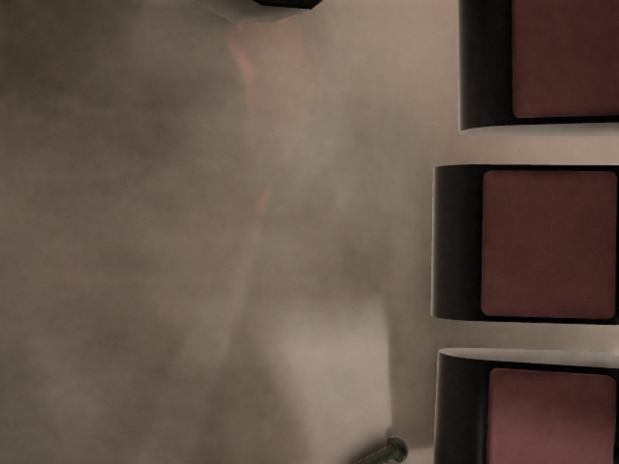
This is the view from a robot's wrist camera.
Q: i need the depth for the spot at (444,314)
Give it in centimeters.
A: 12 centimetres
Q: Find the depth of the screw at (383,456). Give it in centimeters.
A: 13 centimetres
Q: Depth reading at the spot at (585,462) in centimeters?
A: 11 centimetres
